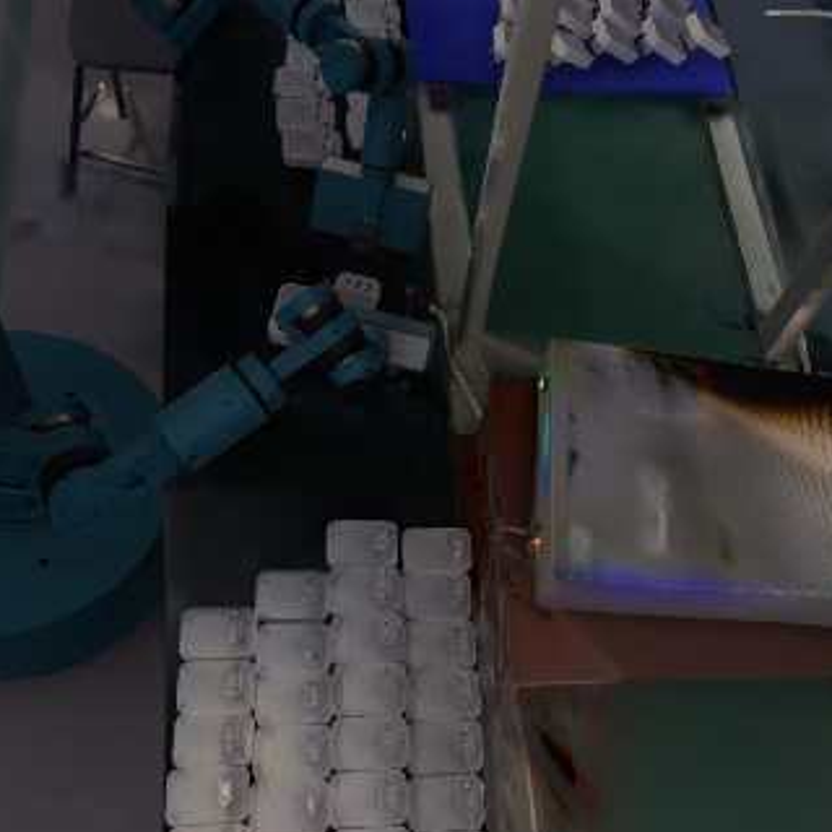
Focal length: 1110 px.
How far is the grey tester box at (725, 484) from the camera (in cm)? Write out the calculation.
Physical span: about 30.9 cm
Endpoints: (717, 618), (733, 361)
Span in pixels = sqrt((733 - 717)^2 + (618 - 361)^2) = 257 px
Distance = focal length * physical span / span in pixels = 1110 * 30.9 / 257 = 133.5 cm
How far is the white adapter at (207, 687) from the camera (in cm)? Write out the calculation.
Physical span: about 8.3 cm
Endpoints: (176, 687), (254, 687)
Span in pixels = 254 - 176 = 78 px
Distance = focal length * physical span / span in pixels = 1110 * 8.3 / 78 = 118.1 cm
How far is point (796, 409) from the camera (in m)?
1.306
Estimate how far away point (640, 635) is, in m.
1.233
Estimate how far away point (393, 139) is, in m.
1.332
